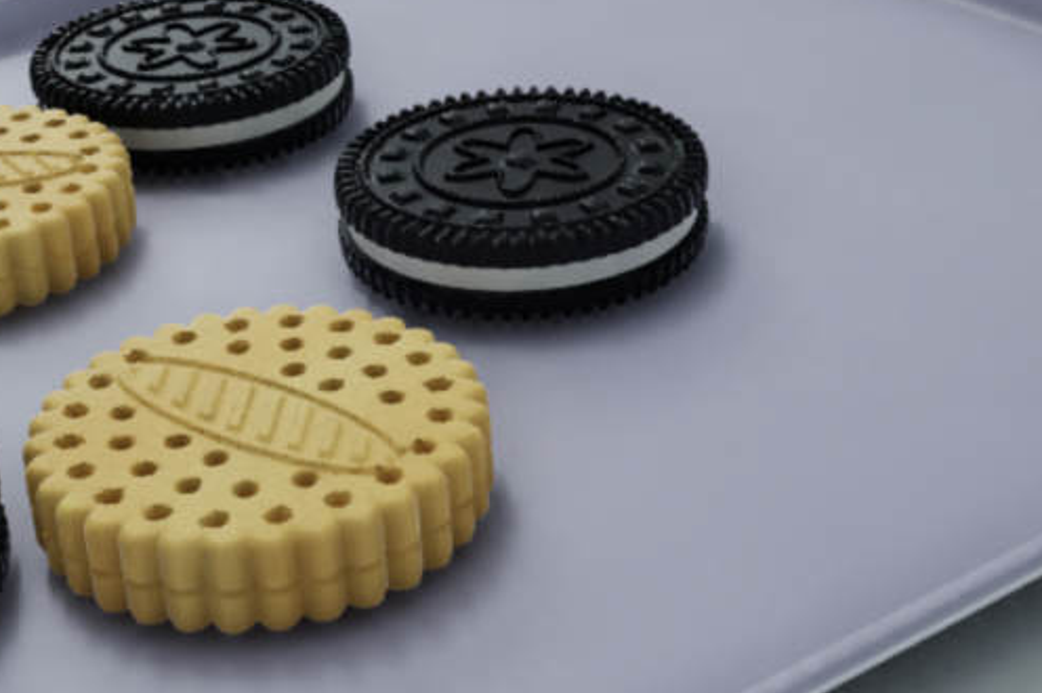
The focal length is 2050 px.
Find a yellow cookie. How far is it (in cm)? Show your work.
Position in the image: (374, 460)
Endpoints: (27, 488), (491, 448)
Size in the image = sqrt((491 - 27)**2 + (488 - 448)**2) = 466 px
Physical size ~ 4.7 cm
Distance = focal length * physical size / size in the image = 2050 * 4.7 / 466 = 20.7 cm
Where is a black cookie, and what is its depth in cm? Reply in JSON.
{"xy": [219, 97], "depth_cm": 29.4}
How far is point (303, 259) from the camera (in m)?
0.274
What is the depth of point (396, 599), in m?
0.206
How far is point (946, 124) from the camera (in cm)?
29.9
